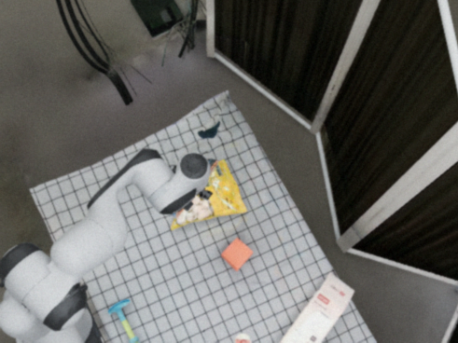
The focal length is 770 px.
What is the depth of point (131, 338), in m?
2.321
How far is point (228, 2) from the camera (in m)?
2.687
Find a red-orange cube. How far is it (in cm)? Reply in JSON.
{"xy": [240, 249], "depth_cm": 237.9}
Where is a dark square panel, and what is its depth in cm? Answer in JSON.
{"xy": [163, 10], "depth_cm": 328.7}
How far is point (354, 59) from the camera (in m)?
2.365
